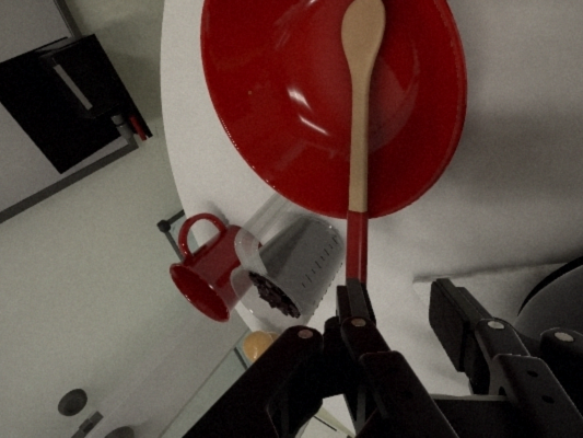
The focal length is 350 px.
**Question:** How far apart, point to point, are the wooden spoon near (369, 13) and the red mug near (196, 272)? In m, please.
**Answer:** I get 0.284 metres.

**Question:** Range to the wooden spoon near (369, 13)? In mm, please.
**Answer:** I'd say 186 millimetres.

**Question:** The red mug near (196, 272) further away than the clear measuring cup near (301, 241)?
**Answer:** Yes

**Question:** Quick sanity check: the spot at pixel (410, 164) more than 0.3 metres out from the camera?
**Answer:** No

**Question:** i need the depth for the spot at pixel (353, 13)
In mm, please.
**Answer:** I'd say 193 millimetres.

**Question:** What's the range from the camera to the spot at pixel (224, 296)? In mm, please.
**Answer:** Roughly 374 millimetres.

